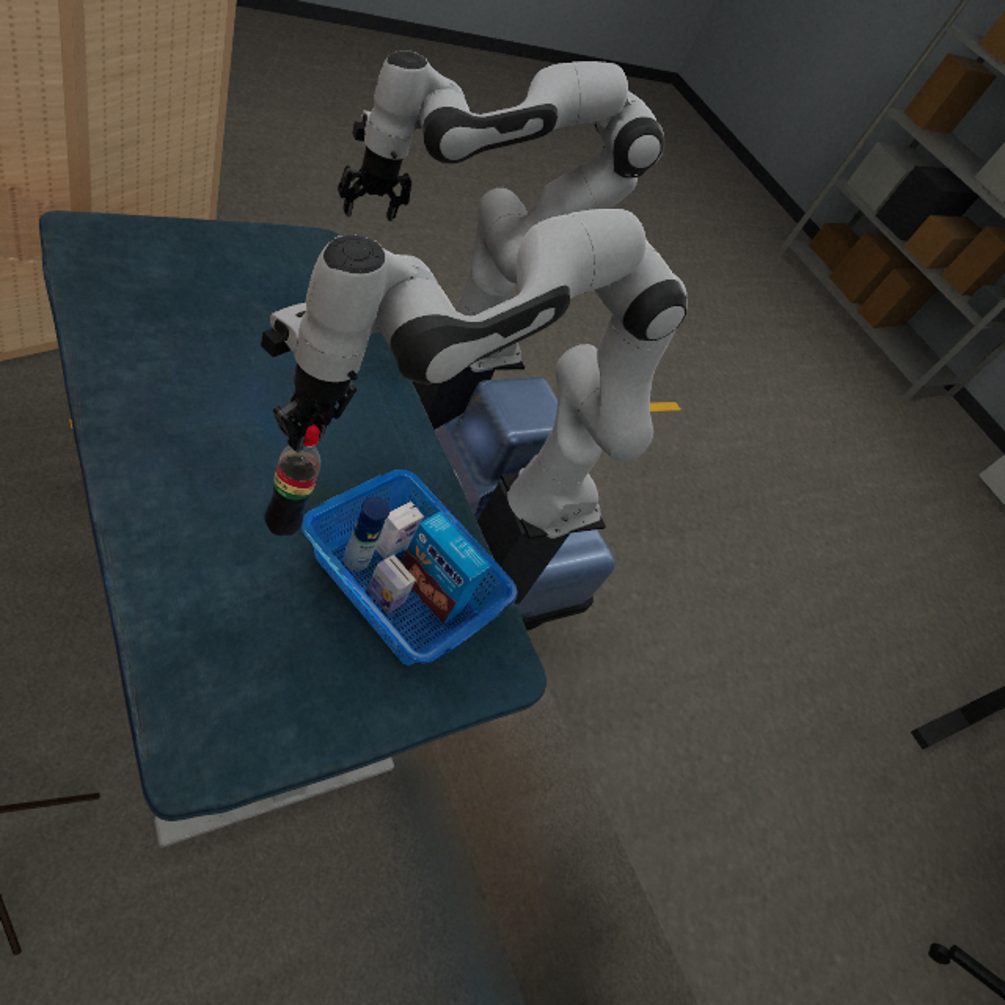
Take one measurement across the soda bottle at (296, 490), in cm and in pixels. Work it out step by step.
Actual size ≈ 5.8 cm
Opposite edges: (273, 484), (310, 494)
Apparent size = √((310 - 273)² + (494 - 484)²) = 38 px
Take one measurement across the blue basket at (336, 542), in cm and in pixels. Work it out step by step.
Actual size ≈ 35.5 cm
Opposite edges: (347, 490), (469, 636)
Apparent size = √((469 - 347)² + (636 - 490)²) = 190 px
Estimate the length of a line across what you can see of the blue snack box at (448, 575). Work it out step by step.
Actual size ≈ 15.4 cm
Opposite edges: (413, 535), (469, 598)
Apparent size = √((469 - 413)² + (598 - 535)²) = 84 px
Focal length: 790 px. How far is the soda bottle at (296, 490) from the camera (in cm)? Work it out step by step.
Distance from the camera = focal length · actual size / apparent size = 790 · 5.8 / 38 = 120.6 cm
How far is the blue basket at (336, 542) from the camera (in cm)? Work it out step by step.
Distance from the camera = focal length · actual size / apparent size = 790 · 35.5 / 190 = 147.6 cm
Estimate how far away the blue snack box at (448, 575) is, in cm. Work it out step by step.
Distance from the camera = focal length · actual size / apparent size = 790 · 15.4 / 84 = 144.8 cm
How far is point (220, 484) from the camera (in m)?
1.507
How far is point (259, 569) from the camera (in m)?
1.429
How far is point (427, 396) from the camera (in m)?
2.060
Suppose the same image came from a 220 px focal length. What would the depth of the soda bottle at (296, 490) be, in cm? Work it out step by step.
Distance from the camera = focal length · actual size / apparent size = 220 · 5.8 / 38 = 33.6 cm
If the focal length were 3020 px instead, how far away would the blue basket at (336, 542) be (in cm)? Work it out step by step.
Distance from the camera = focal length · actual size / apparent size = 3020 · 35.5 / 190 = 564.3 cm
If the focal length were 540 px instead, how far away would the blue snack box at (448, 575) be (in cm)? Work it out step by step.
Distance from the camera = focal length · actual size / apparent size = 540 · 15.4 / 84 = 99.0 cm
